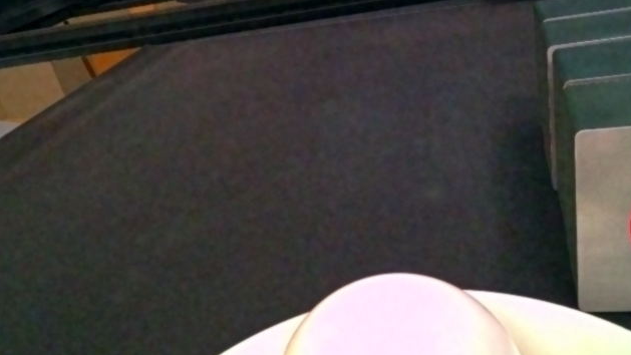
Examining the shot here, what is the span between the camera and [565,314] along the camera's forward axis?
3.91 inches

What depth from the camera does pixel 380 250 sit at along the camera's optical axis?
149mm

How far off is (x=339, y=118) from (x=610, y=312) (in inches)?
5.29

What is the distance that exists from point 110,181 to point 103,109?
0.093 meters

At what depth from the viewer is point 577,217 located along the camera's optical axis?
10.6cm

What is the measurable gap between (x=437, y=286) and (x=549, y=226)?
0.229 ft

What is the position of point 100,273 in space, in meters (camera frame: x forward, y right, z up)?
(0.168, -0.057, -0.026)

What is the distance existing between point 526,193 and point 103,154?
0.545ft

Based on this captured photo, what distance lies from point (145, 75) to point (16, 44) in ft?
0.496

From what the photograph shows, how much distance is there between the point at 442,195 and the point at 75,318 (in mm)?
98

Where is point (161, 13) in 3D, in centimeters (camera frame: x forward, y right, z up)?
(41.0, -10.1, 10.8)

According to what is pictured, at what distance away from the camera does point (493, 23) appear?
30.1 cm

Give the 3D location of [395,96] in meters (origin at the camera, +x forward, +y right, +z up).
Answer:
(0.239, 0.032, 0.032)

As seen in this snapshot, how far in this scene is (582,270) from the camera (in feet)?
0.363

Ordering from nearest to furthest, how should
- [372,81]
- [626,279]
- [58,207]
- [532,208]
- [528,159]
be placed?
1. [626,279]
2. [532,208]
3. [528,159]
4. [58,207]
5. [372,81]

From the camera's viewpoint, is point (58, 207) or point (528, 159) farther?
point (58, 207)

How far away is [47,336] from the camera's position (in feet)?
0.484

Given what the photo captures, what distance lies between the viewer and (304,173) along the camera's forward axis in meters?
0.195

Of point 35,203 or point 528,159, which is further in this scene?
point 35,203

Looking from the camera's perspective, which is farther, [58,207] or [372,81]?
[372,81]

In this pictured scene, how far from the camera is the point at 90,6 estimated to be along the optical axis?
0.608 metres

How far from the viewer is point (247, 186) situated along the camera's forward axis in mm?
196

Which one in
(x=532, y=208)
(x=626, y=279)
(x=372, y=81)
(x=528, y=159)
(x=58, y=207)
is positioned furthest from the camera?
(x=372, y=81)
